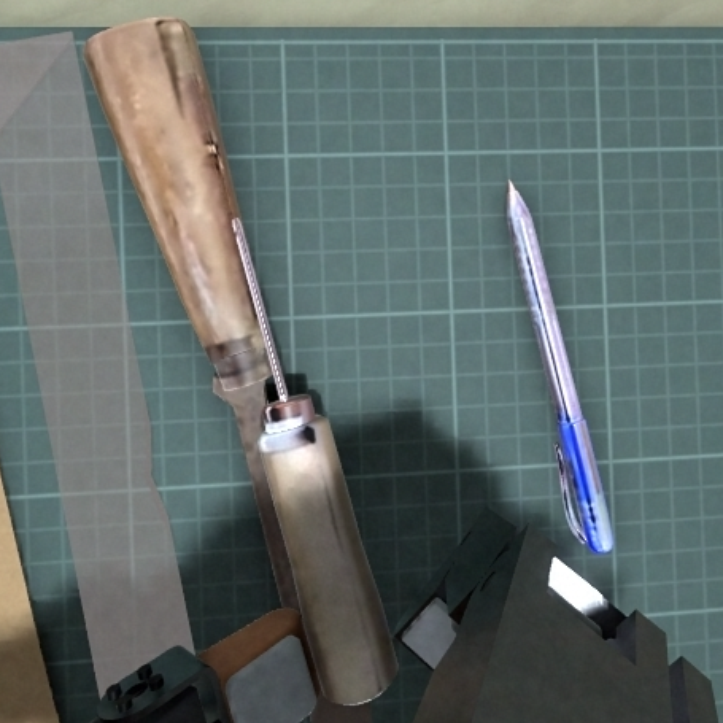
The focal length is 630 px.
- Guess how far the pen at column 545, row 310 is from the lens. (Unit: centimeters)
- Close to 23.6 centimeters.
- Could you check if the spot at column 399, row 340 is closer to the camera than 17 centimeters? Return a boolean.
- false
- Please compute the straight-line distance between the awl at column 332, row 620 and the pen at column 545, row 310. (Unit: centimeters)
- It comes to 12.9 centimeters.
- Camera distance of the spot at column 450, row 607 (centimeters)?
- Approximately 14.6 centimeters.
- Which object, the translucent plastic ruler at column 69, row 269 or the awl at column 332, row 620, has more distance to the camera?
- The translucent plastic ruler.
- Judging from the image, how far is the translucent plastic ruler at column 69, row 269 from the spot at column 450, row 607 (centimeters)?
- It's about 17.5 centimeters.
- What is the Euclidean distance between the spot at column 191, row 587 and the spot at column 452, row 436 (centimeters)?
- About 11.2 centimeters, straight-line.
